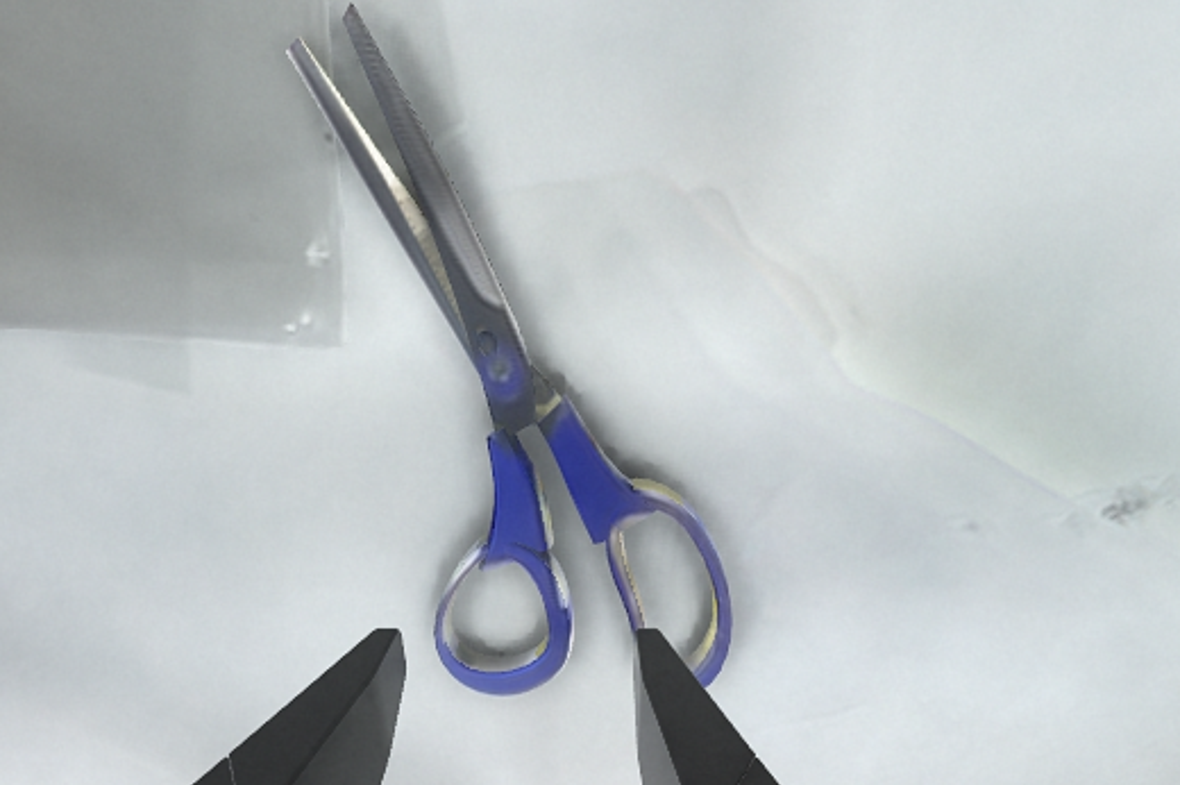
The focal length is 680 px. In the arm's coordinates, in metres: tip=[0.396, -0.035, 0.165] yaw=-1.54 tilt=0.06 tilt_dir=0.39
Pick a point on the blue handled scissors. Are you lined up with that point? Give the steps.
Blue handled scissors: at (602, 486)
Where the gripper would land: (551, 468)
Error right in the picture ~ 0.014 m
Error up in the picture ~ 0.000 m
Picture right, in the arm's axes = (cos(yaw), sin(yaw)) = (cos(-1.54), sin(-1.54)) = (0.031, -1.000)
Picture up, in the arm's axes = (-sin(yaw), cos(yaw)) = (1.000, 0.031)
Move = error right * picture right + error up * picture up = 0.014 * (0.031, -1.000) + 0.000 * (1.000, 0.031) = (0.000, -0.014) m
New position = tip + move = (0.396, -0.035) + (0.000, -0.014) = (0.396, -0.049) m
Distance to move = sqrt(0.000**2 + (-0.014)**2) = 0.014 m
Lined up (within 0.02 m)? 0.014 < 0.02, so yes
